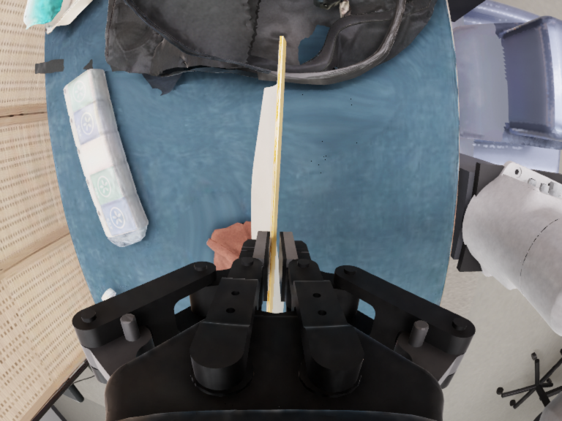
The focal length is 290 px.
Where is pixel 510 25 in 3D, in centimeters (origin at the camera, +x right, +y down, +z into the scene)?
(44.5, -35.9, 34.5)

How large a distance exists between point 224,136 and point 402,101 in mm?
247

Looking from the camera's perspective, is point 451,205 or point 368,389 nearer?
point 368,389

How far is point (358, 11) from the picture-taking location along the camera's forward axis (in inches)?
11.66

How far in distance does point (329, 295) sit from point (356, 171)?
1.029ft

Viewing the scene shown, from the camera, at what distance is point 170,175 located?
0.418m

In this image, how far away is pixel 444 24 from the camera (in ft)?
0.947

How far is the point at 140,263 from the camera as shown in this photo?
48.2cm

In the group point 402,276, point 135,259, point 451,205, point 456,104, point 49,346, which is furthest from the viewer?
point 49,346

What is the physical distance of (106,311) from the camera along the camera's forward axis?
0.240ft

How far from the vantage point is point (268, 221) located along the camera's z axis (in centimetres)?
23.3

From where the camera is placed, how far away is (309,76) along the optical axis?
31.2cm

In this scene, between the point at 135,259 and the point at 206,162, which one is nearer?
the point at 206,162

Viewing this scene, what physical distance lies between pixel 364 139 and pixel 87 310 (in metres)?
0.358

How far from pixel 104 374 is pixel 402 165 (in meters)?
0.385

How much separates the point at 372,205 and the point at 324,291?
32.2 centimetres

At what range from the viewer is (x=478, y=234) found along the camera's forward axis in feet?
1.081

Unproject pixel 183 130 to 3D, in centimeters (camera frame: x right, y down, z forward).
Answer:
(-14.3, -11.7, 39.3)

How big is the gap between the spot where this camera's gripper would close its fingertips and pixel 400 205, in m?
0.285

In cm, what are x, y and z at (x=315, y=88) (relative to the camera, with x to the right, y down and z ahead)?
(4.4, -15.9, 34.9)

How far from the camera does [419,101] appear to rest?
1.086ft

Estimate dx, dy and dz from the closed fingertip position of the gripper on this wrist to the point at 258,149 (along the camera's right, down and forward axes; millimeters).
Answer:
(-18, -81, 116)

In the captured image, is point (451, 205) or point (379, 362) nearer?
point (379, 362)

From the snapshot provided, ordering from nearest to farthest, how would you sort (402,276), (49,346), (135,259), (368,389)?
(368,389)
(402,276)
(135,259)
(49,346)

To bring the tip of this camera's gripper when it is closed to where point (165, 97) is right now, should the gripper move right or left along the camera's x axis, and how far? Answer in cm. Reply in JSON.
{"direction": "left", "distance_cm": 16.9}

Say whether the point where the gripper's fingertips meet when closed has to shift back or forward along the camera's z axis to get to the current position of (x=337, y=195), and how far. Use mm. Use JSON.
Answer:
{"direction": "forward", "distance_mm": 236}

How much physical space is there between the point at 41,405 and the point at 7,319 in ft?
1.025
